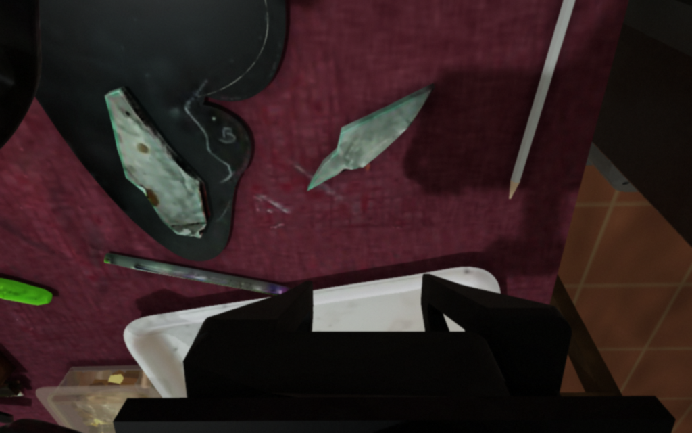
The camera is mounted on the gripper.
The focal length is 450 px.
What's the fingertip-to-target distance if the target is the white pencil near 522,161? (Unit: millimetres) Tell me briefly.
About 148 mm straight-line.
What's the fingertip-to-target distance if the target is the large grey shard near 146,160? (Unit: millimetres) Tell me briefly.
About 168 mm straight-line.
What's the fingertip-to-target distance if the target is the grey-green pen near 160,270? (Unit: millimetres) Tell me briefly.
About 203 mm straight-line.
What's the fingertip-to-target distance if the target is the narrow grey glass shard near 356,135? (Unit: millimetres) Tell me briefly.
About 111 mm straight-line.
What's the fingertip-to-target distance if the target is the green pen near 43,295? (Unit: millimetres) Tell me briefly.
About 290 mm straight-line.
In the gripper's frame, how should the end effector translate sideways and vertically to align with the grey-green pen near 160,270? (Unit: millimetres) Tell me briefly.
The gripper should go 145 mm left and 58 mm down.
